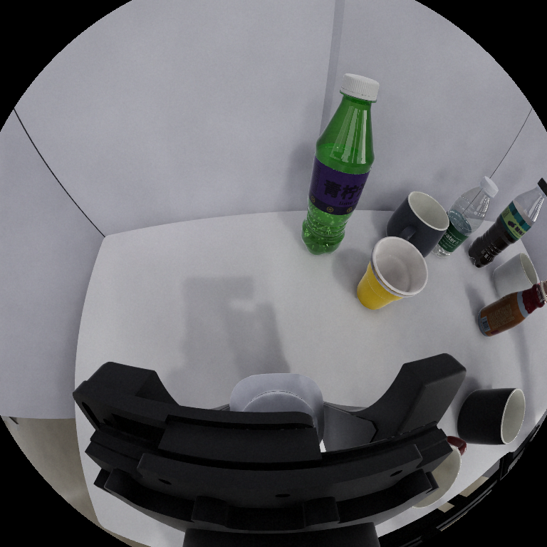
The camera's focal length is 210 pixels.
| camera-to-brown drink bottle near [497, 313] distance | 8.1 inches |
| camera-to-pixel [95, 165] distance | 8.1 inches |
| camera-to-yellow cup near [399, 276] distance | 9.8 inches |
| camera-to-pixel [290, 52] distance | 5.1 inches |
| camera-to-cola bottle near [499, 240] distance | 9.0 inches |
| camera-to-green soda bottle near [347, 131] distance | 5.7 inches |
